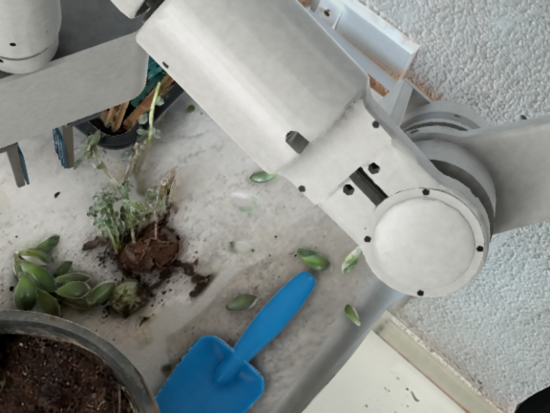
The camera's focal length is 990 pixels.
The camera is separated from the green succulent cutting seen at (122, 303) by 88.3 cm.
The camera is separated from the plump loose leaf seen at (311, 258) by 92.2 cm.
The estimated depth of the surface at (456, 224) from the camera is 49.1 cm.
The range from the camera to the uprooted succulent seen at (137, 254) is 88.4 cm.
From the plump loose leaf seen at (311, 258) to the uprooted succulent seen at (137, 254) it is 16.2 cm.
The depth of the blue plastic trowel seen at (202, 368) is 87.7 cm.
